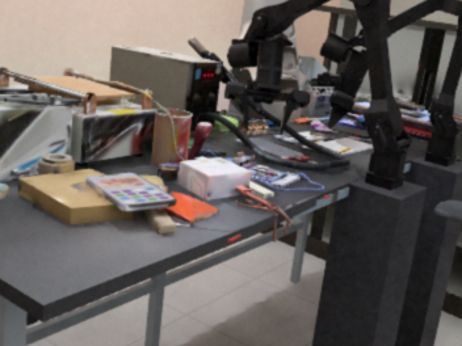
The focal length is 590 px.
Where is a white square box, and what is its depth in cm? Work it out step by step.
Location: (198, 178)
Endpoints: (178, 182), (250, 175)
Size in pixels = sqrt((250 - 178)^2 + (182 - 175)^2) = 72 px
Actual size ≈ 12.5 cm
Distance from the camera = focal length * actual size / size in pixels = 590 * 12.5 / 72 = 102.4 cm
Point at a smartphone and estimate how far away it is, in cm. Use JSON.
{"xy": [117, 192], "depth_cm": 85.3}
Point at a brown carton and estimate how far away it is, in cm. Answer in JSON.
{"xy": [67, 206], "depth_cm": 80.1}
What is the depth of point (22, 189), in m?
0.873
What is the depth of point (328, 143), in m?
1.494
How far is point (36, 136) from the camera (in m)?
0.955
